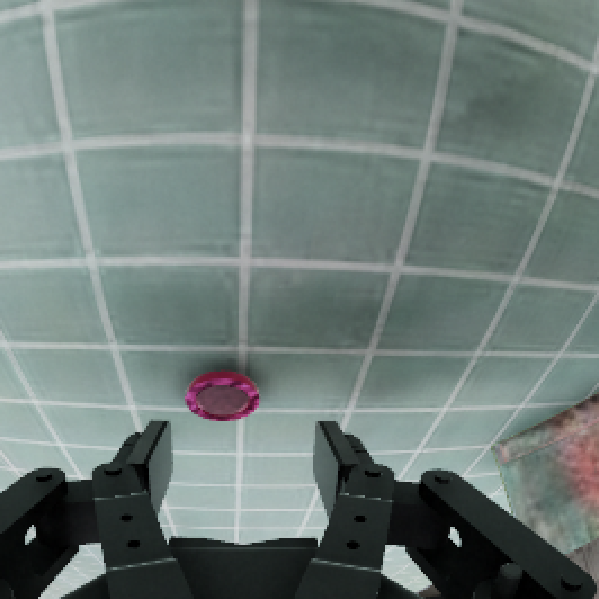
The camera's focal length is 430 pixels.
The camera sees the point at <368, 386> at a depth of 17.6 cm.
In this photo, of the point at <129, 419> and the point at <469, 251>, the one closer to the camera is the point at <469, 251>.
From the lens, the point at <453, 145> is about 11.0 cm away.
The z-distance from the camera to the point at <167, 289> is 13.4 cm.
